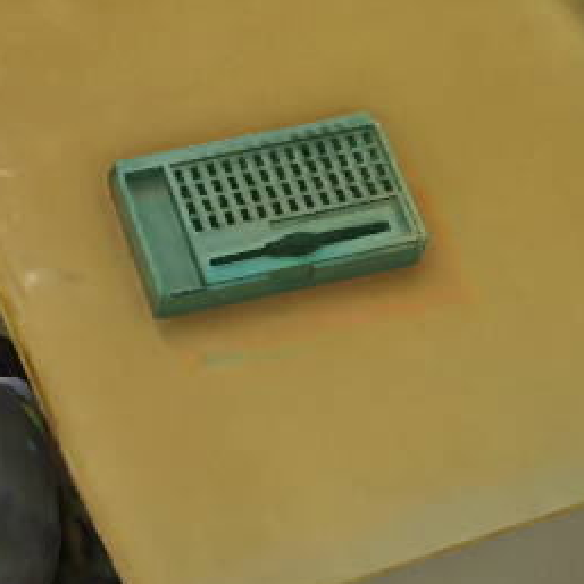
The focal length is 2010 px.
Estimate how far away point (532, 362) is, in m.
0.835
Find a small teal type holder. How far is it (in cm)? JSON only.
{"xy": [298, 182], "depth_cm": 85.1}
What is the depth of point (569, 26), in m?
0.917
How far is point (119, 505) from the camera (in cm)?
79.2
